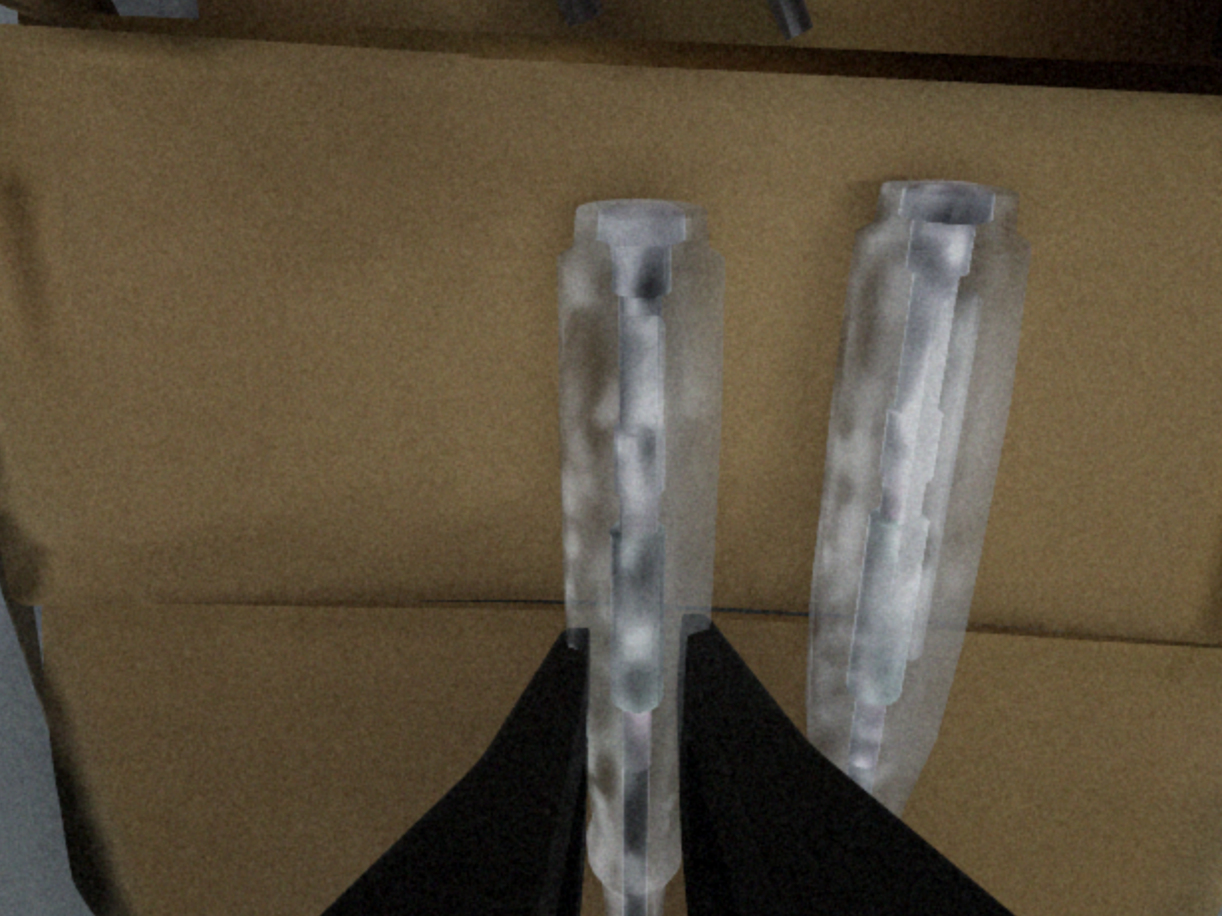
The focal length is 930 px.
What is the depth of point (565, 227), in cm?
10.1
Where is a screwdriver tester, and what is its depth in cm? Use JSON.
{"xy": [674, 291], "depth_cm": 8.5}
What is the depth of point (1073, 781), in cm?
12.2
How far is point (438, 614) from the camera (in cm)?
12.3
